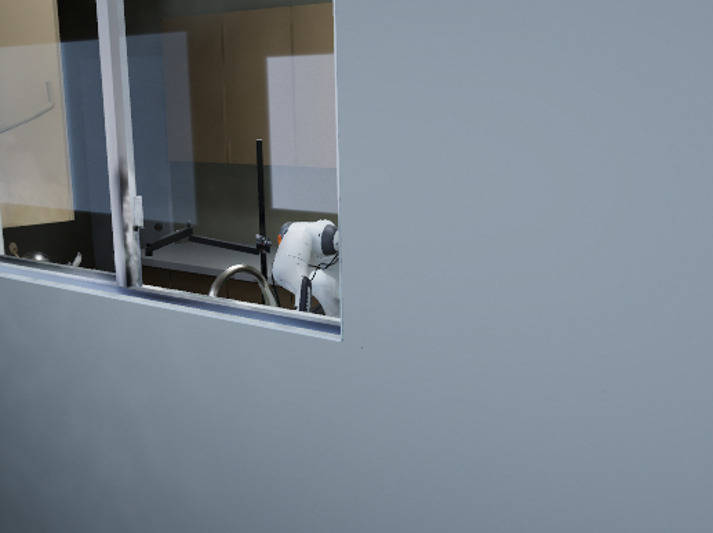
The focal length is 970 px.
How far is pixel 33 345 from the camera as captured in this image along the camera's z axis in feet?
9.423

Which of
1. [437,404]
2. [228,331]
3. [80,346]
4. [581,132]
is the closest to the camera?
[581,132]

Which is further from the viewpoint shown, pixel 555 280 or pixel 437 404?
pixel 437 404

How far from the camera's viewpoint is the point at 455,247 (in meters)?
1.834

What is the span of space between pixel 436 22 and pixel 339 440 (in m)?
0.904

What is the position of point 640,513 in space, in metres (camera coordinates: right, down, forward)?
(0.495, 0.430, 1.653)

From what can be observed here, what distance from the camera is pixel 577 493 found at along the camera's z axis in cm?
173.2

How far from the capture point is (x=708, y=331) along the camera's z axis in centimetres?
153.2

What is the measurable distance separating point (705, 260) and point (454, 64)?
582 millimetres

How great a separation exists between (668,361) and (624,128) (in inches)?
15.41

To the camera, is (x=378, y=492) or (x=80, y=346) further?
(x=80, y=346)

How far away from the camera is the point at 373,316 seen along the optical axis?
6.541 ft

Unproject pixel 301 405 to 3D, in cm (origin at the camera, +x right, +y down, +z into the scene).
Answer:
(-12.4, 31.3, 217.0)

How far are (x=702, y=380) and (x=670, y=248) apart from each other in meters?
0.222

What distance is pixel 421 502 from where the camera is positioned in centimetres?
197.8

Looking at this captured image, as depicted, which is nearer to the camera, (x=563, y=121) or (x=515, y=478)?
(x=563, y=121)

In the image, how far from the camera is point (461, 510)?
75.29 inches

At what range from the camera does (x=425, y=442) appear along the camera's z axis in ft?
6.394

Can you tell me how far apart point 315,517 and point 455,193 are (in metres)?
0.851

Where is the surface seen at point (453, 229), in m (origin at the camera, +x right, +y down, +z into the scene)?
(0.183, -0.070, 1.832)

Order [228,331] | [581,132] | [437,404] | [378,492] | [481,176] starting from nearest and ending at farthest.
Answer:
[581,132], [481,176], [437,404], [378,492], [228,331]

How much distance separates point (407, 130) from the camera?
1870mm

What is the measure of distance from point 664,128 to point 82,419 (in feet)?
6.177
